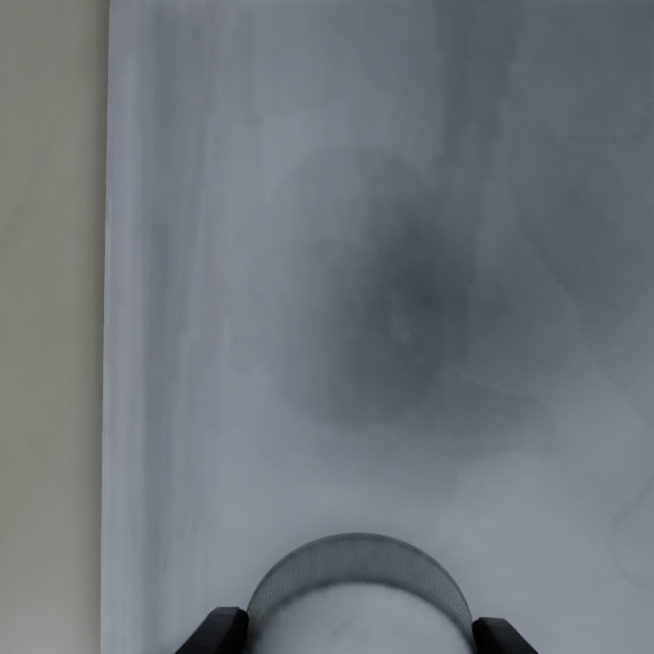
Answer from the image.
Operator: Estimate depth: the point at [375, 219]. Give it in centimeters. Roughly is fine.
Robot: 14 cm
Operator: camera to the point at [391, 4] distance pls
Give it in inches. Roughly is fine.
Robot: 5 in
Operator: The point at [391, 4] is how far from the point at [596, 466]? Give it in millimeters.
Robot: 106 mm
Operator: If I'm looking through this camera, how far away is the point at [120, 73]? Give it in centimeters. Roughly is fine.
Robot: 12 cm
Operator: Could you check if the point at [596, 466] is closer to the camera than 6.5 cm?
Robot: no
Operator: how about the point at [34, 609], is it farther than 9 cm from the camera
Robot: yes
